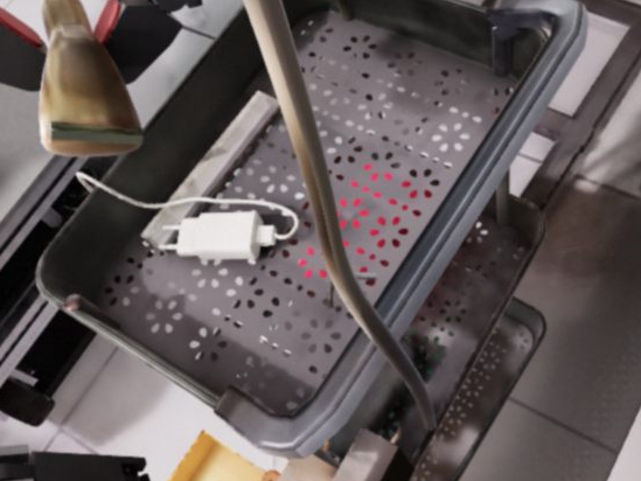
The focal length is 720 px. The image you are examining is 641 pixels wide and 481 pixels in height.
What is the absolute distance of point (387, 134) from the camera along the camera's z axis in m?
0.611

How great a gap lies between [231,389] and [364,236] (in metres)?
0.180

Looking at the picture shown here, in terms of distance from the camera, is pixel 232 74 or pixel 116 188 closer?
pixel 116 188

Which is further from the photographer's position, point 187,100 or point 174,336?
point 187,100

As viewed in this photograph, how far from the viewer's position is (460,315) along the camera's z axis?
816mm

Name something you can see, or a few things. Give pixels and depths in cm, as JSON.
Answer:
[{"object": "white charging cable", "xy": [269, 236], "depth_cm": 57.5}, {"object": "black cart tray", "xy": [497, 63], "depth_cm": 59.6}, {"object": "white charger block", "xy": [201, 230], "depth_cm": 58.6}, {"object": "long flat greyish strip", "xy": [217, 168], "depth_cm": 62.7}]

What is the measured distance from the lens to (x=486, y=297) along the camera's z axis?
818 millimetres

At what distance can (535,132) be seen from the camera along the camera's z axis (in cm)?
126.0

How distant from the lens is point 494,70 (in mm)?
608

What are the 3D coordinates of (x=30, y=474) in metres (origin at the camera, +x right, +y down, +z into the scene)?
(-0.204, 0.166, 0.513)

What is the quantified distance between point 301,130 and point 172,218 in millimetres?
410

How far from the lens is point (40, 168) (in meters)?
0.933

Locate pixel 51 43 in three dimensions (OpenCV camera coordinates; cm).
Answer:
(-14.8, -10.8, 40.7)

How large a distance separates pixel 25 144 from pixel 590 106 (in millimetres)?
902

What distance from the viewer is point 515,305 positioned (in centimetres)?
106.2

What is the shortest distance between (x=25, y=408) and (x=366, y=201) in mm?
786

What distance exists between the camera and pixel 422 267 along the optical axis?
1.411 ft

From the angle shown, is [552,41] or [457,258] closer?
[552,41]
